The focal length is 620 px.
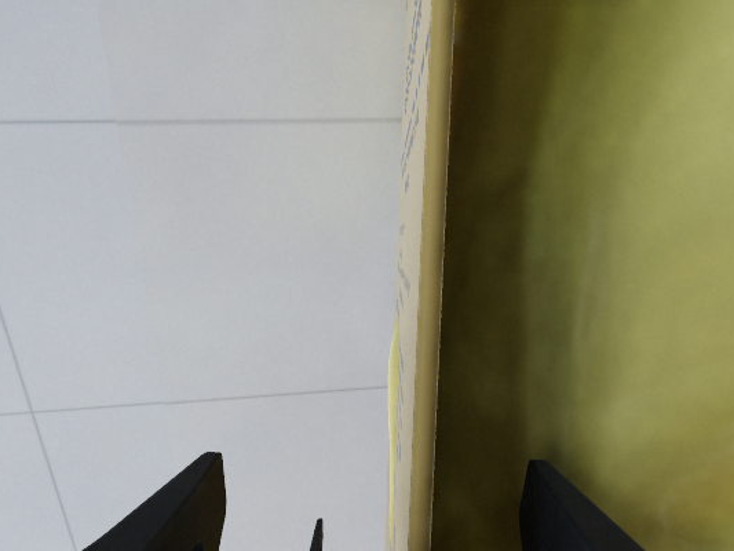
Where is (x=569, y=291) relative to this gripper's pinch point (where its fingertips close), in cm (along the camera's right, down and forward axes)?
(3.6, -3.4, 0.3)

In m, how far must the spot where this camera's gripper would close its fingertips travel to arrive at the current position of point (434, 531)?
0.038

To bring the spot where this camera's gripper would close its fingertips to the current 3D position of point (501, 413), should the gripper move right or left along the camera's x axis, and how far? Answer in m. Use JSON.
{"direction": "right", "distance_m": 0.028}

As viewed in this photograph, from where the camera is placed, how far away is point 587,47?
13.4 cm

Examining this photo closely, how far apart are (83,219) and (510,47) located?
1.716 ft

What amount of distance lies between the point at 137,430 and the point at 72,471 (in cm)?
10.2

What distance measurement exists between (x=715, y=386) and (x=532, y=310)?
0.113 feet

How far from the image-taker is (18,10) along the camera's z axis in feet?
1.632

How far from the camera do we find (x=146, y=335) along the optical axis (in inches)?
26.41

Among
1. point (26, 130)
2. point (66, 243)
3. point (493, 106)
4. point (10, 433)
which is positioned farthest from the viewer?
point (10, 433)

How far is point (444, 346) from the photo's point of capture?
0.479ft

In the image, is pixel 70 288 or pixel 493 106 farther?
pixel 70 288

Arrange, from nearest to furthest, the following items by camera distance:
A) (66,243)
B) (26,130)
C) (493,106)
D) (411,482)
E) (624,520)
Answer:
(411,482)
(624,520)
(493,106)
(26,130)
(66,243)

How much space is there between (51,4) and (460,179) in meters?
0.472

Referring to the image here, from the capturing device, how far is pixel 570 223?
116mm

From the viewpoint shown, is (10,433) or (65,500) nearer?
(10,433)

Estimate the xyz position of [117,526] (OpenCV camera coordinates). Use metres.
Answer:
(-0.033, 0.033, 0.082)

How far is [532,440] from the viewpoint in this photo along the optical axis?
12.4cm

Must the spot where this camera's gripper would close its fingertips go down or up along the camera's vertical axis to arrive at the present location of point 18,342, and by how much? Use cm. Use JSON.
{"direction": "down", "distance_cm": 3.3}

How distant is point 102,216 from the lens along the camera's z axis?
23.45 inches

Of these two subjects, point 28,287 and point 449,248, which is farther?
point 28,287

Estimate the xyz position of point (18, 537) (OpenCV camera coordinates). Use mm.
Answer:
(-445, 335, 796)

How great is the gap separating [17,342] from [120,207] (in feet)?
0.644

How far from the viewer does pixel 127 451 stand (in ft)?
2.459

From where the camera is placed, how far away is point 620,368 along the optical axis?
0.111 m

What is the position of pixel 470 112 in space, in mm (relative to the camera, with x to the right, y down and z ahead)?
(31, -49, 186)

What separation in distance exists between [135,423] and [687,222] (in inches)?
28.56
